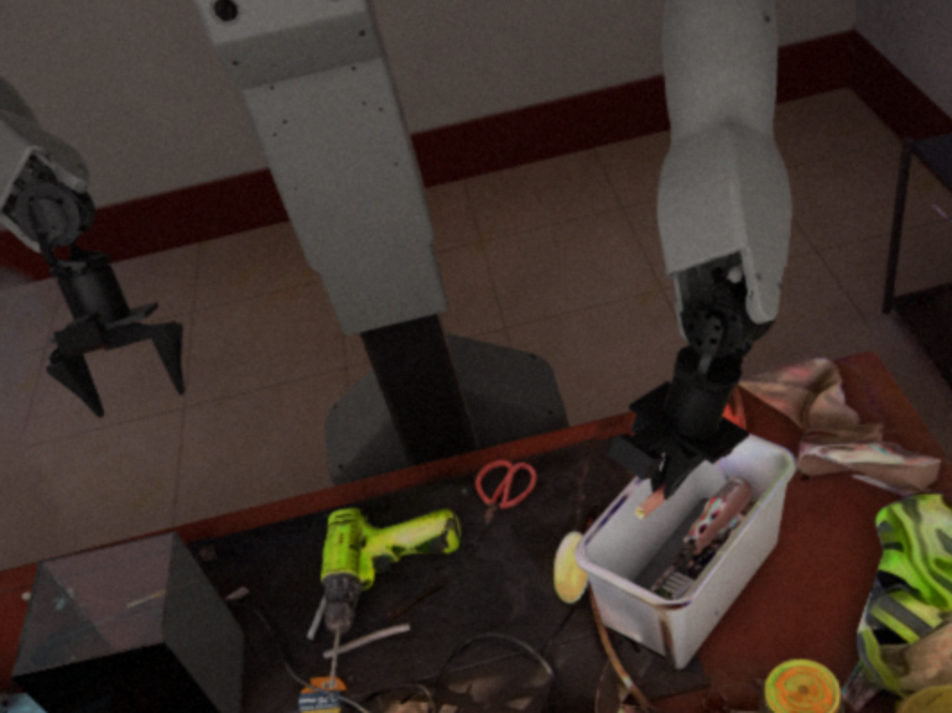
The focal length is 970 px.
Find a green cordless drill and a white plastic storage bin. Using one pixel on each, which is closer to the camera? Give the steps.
Green cordless drill: pixel (352, 534), depth: about 121.3 cm
White plastic storage bin: pixel (734, 565), depth: about 105.8 cm
Depths: 105.8 < 121.3
Closer to the camera: white plastic storage bin
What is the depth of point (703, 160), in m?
0.850
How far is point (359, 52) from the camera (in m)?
1.169
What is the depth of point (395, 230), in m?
1.359
